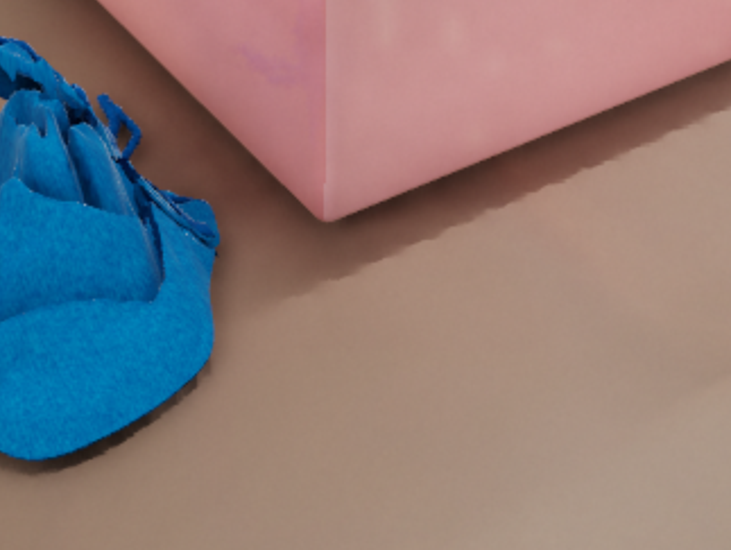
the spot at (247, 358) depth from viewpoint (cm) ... 36.4
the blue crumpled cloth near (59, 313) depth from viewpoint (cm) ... 34.0
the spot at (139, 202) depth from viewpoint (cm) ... 38.5
